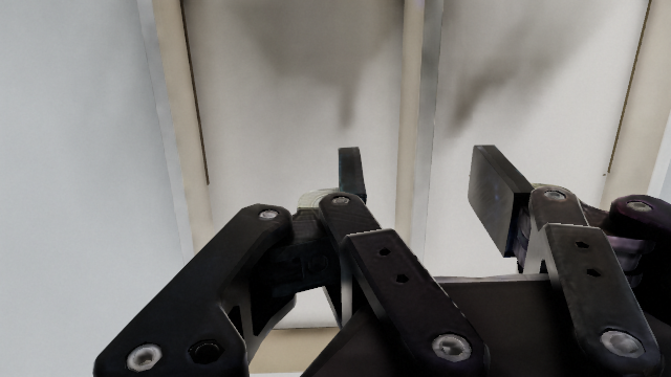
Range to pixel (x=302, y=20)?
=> That's 17.9 centimetres.
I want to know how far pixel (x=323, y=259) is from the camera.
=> About 12.8 centimetres from the camera.
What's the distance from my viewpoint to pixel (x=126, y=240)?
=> Roughly 22.2 centimetres from the viewpoint.
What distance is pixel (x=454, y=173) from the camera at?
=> About 20.7 centimetres from the camera.
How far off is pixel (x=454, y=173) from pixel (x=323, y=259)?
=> The distance is about 9.9 centimetres.
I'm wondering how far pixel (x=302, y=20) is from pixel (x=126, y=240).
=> It comes to 12.6 centimetres.
